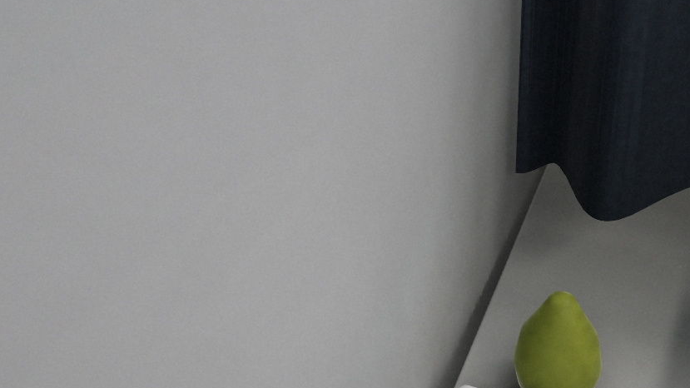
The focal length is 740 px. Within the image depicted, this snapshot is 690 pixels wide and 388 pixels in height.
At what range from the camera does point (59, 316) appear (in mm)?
98

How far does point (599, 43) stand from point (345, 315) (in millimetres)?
143

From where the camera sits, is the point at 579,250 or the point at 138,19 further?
the point at 579,250

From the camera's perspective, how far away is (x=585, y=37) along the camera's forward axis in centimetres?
27.7

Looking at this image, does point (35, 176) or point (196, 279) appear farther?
point (196, 279)

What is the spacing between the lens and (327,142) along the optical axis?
16.3 centimetres

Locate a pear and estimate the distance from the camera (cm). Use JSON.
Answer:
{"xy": [564, 360], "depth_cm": 23.8}

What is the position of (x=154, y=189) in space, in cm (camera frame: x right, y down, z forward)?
(-2.9, -0.1, 11.1)

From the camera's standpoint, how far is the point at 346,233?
0.592ft

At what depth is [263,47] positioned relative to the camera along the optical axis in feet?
0.44

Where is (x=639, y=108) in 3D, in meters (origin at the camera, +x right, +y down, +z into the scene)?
(0.104, -0.030, 0.264)

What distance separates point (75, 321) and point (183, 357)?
0.03 m

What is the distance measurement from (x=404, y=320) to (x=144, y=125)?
0.14 m

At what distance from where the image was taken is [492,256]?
334 mm

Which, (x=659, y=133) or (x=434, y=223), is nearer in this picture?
(x=434, y=223)

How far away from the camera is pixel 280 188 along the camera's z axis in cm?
14.7

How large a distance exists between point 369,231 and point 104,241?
0.324 ft

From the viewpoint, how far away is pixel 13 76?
0.279 feet
